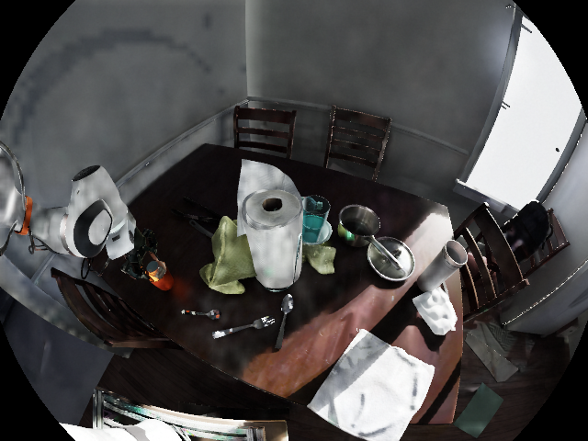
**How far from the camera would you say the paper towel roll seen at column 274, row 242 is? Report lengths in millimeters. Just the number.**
440

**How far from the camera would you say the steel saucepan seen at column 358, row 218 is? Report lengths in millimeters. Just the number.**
808

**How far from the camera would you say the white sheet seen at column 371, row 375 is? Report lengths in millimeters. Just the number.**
440

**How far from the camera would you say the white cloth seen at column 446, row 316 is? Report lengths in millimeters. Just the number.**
532

